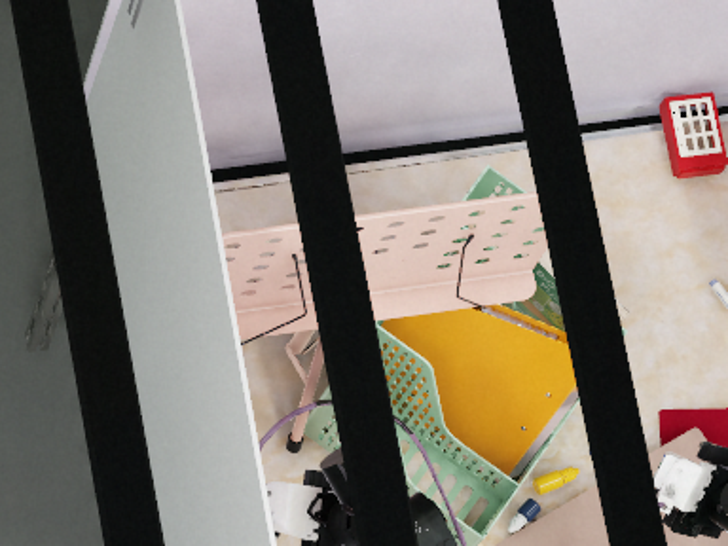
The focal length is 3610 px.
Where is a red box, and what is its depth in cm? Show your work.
Location: (719, 162)
Edges: (685, 95), (701, 176)
Size in the image = √((701 - 685)² + (176 - 95)²) = 83 px
Real size ≈ 10.6 cm
Depth = focal length · real size / size in the image = 3610 · 10.6 / 83 = 461.0 cm
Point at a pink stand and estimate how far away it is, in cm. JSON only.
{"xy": [408, 289], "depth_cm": 403.6}
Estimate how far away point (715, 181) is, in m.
4.593
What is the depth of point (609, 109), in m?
4.624
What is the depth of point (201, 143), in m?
3.534
